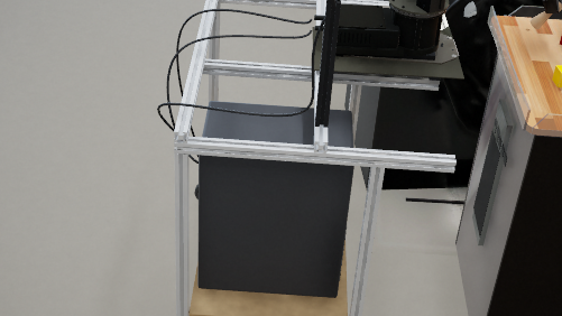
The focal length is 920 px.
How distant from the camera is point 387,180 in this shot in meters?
2.174

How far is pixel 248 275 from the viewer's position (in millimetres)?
1607

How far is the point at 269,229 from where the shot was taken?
154.4cm

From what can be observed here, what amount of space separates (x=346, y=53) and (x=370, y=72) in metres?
0.059

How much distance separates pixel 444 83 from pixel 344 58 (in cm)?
53.4

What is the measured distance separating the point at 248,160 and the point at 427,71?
34.1 centimetres

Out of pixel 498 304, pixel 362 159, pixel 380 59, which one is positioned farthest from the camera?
pixel 498 304

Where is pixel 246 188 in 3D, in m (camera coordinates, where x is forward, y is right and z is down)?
(1.497, -0.057, 0.050)

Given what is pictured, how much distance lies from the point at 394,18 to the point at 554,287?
567mm

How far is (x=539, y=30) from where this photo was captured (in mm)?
1730

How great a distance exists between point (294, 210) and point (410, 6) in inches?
15.31

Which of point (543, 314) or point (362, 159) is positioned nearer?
point (362, 159)

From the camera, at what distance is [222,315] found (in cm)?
158.5

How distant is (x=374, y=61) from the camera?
1552mm

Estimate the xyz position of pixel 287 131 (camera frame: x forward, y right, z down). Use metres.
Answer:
(1.521, 0.011, -0.044)

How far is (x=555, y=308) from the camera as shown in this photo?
1677 mm

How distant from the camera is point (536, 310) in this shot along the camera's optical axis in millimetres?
1682

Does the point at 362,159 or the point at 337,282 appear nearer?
the point at 362,159

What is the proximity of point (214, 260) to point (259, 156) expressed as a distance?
28.7 cm

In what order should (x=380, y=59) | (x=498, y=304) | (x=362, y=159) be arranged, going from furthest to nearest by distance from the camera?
(x=498, y=304) > (x=380, y=59) > (x=362, y=159)

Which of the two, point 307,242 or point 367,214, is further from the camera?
point 307,242

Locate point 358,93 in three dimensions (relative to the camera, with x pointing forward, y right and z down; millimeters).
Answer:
(1919, 162, -135)

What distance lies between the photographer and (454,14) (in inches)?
74.33
